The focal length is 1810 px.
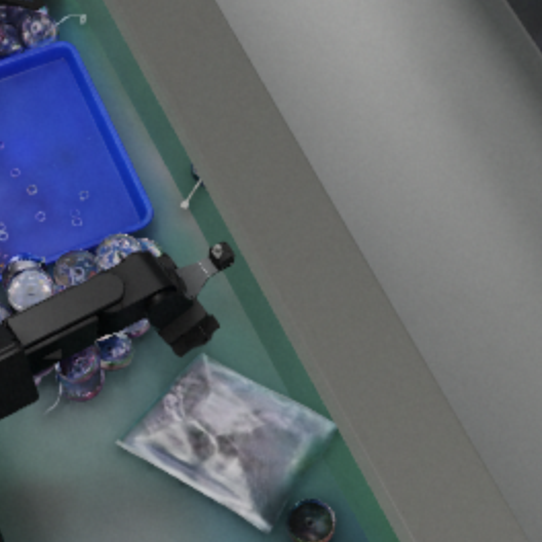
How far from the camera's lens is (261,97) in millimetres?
1301

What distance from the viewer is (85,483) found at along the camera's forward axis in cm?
238.7

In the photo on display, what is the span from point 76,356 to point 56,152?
0.35 meters

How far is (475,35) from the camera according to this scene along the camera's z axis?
4.811 feet

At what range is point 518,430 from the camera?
1.70 m

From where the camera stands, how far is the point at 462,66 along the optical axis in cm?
151.1

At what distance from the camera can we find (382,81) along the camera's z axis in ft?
5.55

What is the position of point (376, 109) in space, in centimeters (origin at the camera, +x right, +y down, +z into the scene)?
(10.2, -15.5, 173.2)

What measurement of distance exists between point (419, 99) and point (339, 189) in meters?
0.31

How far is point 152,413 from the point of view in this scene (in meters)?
2.42

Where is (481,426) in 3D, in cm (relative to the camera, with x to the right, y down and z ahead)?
(20.9, 15.4, 178.3)

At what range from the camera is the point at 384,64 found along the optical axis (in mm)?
1671

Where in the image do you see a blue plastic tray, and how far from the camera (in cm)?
[5, 101], 266.0 cm
